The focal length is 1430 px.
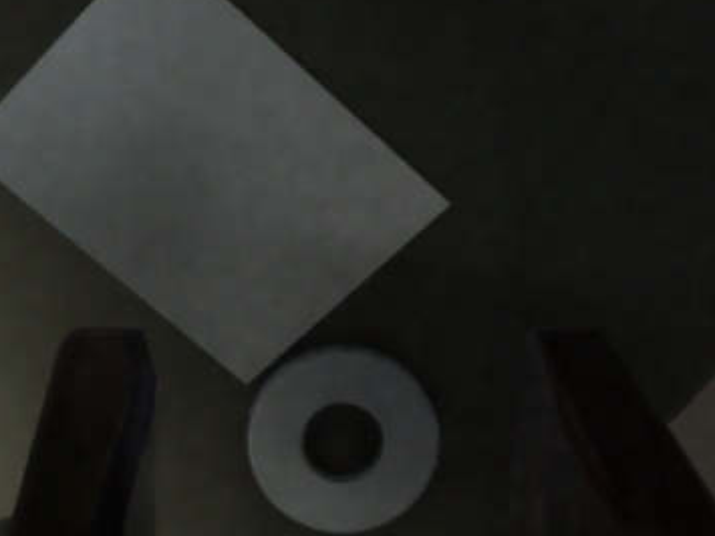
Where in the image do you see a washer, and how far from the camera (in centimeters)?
[367,502], 14.9 centimeters

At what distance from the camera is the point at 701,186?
5.90 inches

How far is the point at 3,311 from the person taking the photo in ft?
0.476

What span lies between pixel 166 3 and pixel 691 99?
2.13 inches

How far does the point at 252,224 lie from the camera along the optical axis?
5.71 inches

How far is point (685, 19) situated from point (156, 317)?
0.062m

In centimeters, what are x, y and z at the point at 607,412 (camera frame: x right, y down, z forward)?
(1.7, 1.0, 10.3)

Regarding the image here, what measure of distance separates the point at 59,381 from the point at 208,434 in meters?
0.046

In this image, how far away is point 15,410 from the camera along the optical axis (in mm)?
147

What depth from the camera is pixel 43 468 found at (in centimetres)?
9.2

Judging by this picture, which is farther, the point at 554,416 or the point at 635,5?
the point at 635,5

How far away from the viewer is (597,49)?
0.147 meters

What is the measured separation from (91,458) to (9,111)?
0.058m

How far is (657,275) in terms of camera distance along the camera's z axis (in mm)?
151

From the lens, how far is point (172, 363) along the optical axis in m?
0.148

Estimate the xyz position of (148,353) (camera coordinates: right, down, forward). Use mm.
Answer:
(-16, 7, 109)

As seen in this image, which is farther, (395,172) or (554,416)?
(395,172)
